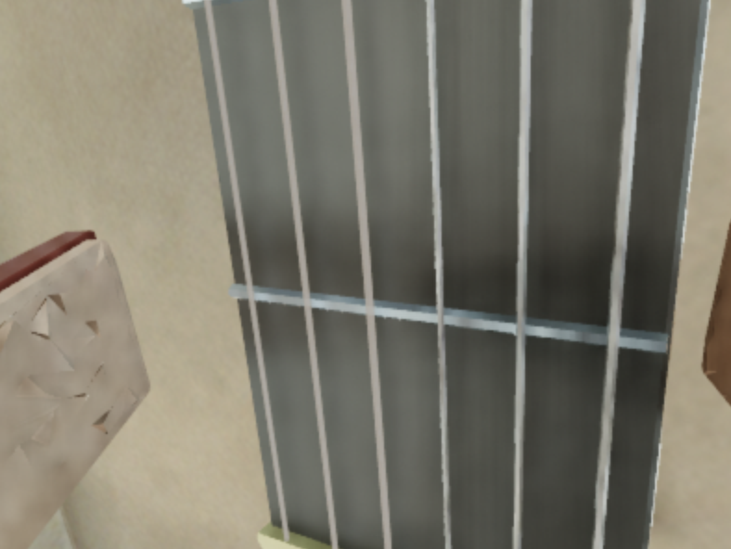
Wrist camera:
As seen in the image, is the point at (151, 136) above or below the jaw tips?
above
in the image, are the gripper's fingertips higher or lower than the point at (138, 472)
higher
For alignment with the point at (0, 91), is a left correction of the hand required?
yes
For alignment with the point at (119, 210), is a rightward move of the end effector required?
no
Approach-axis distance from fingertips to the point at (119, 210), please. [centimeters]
about 17.0cm
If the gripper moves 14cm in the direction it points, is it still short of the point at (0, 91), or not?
yes
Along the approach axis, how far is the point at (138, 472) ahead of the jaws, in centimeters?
about 16.4cm
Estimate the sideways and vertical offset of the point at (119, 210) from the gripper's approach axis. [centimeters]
13.2cm left and 3.6cm down
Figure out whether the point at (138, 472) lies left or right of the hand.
left
